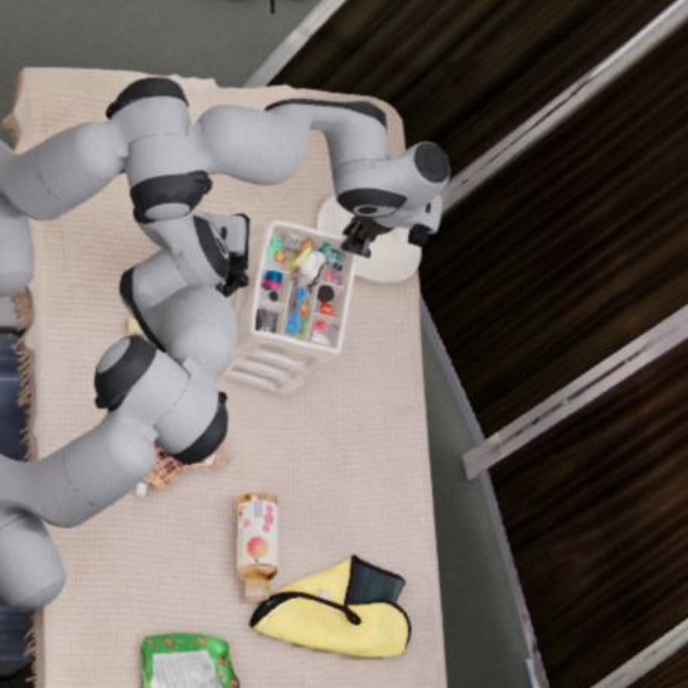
Question: how far the green snack packet at (172, 666) from pixel (473, 258)
[1] 1.28 m [2] 0.59 m [3] 0.27 m [4] 0.12 m
Answer: [1] 1.28 m

Question: How distant is pixel (462, 222) from pixel (497, 492)?
[1] 0.57 m [2] 1.10 m [3] 2.10 m
Answer: [1] 0.57 m

Question: What is the depth value of pixel (515, 446)?
[1] 10.99 m [2] 7.59 m [3] 5.24 m [4] 3.62 m
Answer: [3] 5.24 m

